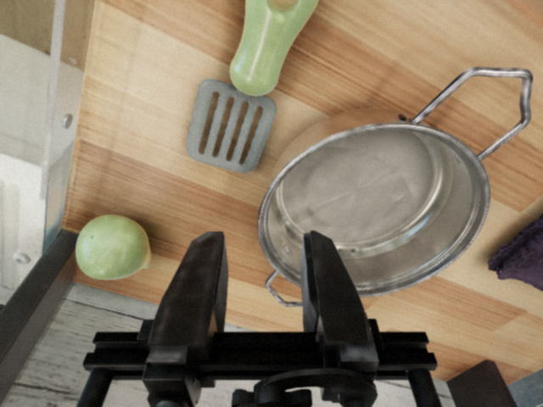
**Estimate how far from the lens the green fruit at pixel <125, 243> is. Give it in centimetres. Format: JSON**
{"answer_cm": 15.6}

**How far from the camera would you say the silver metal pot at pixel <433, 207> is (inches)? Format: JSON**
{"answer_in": 6.7}

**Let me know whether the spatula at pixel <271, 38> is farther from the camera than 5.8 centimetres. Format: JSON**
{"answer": true}

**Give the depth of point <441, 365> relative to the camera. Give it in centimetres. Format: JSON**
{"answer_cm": 28.1}

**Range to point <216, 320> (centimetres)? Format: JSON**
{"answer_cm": 10.4}

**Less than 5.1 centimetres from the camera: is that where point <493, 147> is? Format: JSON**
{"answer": false}

